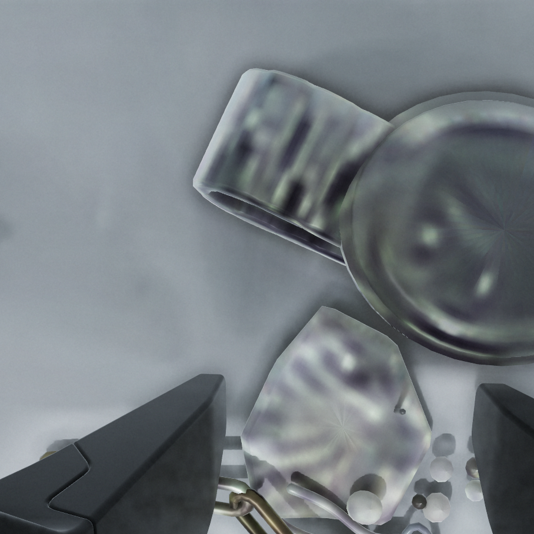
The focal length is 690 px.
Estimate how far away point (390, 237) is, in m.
0.099
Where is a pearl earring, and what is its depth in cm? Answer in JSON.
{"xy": [358, 507], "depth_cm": 11.4}
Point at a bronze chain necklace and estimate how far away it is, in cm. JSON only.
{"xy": [239, 494], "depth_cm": 11.4}
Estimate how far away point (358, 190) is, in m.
0.100
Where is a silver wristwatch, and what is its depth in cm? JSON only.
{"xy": [429, 214], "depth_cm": 9.9}
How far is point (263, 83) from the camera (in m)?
0.101
